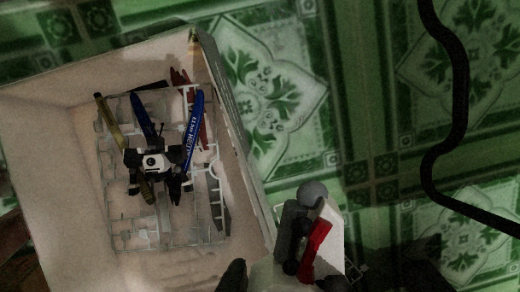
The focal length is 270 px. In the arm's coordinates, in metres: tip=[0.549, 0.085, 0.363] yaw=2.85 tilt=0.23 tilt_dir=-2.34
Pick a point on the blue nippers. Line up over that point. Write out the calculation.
Blue nippers: at (195, 119)
Going straight down, the gripper lands at: (258, 119)
Error right in the image ≈ -0.069 m
Error up in the image ≈ 0.012 m
Image right, in the arm's axes = (cos(yaw), sin(yaw)) = (cos(2.85), sin(2.85)) = (-0.958, 0.287)
Image up, in the arm's axes = (-sin(yaw), cos(yaw)) = (-0.287, -0.958)
Move = error right × image right + error up × image up = -0.069 × (-0.958, 0.287) + 0.012 × (-0.287, -0.958) = (0.063, -0.031) m
Target = tip + move = (0.549, 0.085) + (0.063, -0.031) = (0.612, 0.054) m
Distance to move = √(0.063² + (-0.031)²) = 0.070 m
Lined up to begin with (within 0.02 m)? 0.070 ≥ 0.02, so no
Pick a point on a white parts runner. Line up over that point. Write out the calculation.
White parts runner: at (143, 233)
Going straight down, the gripper lands at: (258, 119)
Error right in the image ≈ -0.142 m
Error up in the image ≈ -0.114 m
Image right, in the arm's axes = (cos(yaw), sin(yaw)) = (cos(2.85), sin(2.85)) = (-0.958, 0.287)
Image up, in the arm's axes = (-sin(yaw), cos(yaw)) = (-0.287, -0.958)
Move = error right × image right + error up × image up = -0.142 × (-0.958, 0.287) + (-0.114) × (-0.287, -0.958) = (0.169, 0.068) m
Target = tip + move = (0.549, 0.085) + (0.169, 0.068) = (0.718, 0.153) m
Distance to move = √(0.169² + 0.068²) = 0.182 m
Lined up to begin with (within 0.02 m)? 0.182 ≥ 0.02, so no
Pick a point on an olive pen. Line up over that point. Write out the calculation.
Olive pen: at (101, 105)
Going straight down, the gripper lands at: (258, 119)
Error right in the image ≈ -0.168 m
Error up in the image ≈ 0.031 m
Image right, in the arm's axes = (cos(yaw), sin(yaw)) = (cos(2.85), sin(2.85)) = (-0.958, 0.287)
Image up, in the arm's axes = (-sin(yaw), cos(yaw)) = (-0.287, -0.958)
Move = error right × image right + error up × image up = -0.168 × (-0.958, 0.287) + 0.031 × (-0.287, -0.958) = (0.152, -0.078) m
Target = tip + move = (0.549, 0.085) + (0.152, -0.078) = (0.701, 0.007) m
Distance to move = √(0.152² + (-0.078)²) = 0.171 m
Lined up to begin with (within 0.02 m)? 0.171 ≥ 0.02, so no
